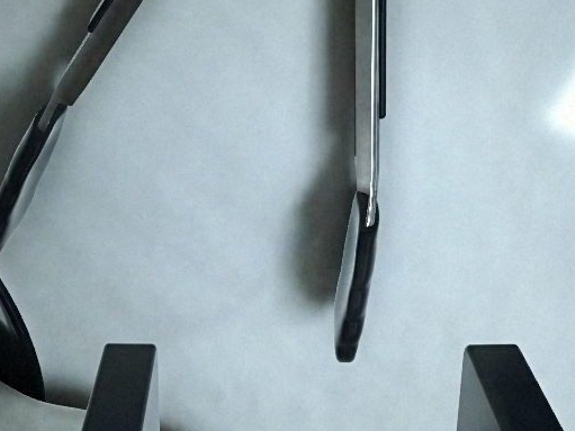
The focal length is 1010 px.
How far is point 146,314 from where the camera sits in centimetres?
32.3

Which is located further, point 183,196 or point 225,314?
point 225,314

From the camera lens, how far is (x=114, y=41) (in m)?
0.251

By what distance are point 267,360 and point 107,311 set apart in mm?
55

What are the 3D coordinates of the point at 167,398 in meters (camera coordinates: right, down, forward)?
(-0.041, 0.063, 0.343)

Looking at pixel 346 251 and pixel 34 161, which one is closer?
pixel 34 161

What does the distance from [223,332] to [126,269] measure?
38 mm

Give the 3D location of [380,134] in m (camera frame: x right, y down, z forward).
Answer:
(0.026, -0.023, 0.282)

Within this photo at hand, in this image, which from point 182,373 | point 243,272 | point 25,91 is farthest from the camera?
point 182,373

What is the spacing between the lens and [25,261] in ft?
1.036

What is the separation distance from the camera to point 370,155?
0.261 meters

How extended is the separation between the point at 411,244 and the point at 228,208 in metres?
0.055

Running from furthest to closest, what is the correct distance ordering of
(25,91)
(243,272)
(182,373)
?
(182,373), (243,272), (25,91)

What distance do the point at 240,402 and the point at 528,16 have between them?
0.160 m

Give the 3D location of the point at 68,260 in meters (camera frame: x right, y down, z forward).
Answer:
(-0.069, 0.014, 0.314)

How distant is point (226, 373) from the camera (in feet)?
1.097

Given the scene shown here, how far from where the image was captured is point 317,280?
311 mm

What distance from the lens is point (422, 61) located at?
0.269 metres

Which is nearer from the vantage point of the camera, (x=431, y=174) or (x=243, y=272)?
(x=431, y=174)

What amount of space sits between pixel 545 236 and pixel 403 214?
4.2 centimetres

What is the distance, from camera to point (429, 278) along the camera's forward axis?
307 millimetres

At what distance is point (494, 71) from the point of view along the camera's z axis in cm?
26.9

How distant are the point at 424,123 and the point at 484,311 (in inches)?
2.68
